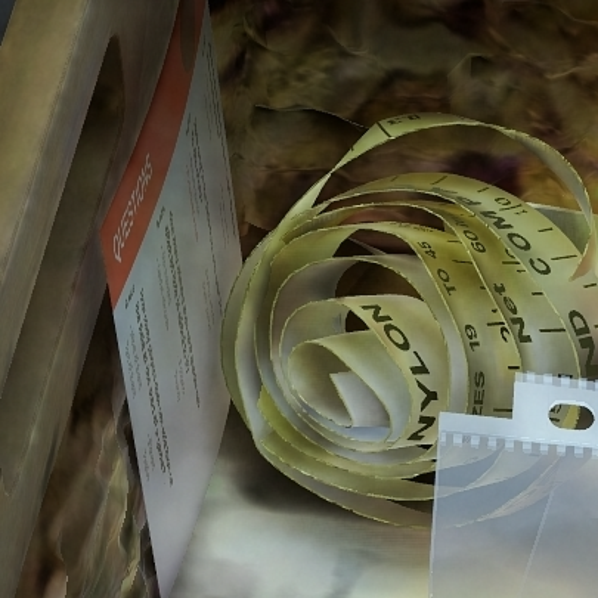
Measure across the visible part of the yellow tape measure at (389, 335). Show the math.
True size: about 6.8 cm
Edge pixels: (252, 436), (585, 191)
Size in pixels = sqrt((585 - 252)^2 + (436 - 191)^2) = 413 px
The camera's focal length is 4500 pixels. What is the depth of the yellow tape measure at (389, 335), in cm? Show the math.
Depth = focal length * true size / size in pixels = 4500 * 6.8 / 413 = 74.1 cm
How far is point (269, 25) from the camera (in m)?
0.720
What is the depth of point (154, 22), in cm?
68.8
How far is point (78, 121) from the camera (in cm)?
64.4
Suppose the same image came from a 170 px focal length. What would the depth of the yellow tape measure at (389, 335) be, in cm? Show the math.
Depth = focal length * true size / size in pixels = 170 * 6.8 / 413 = 2.8 cm
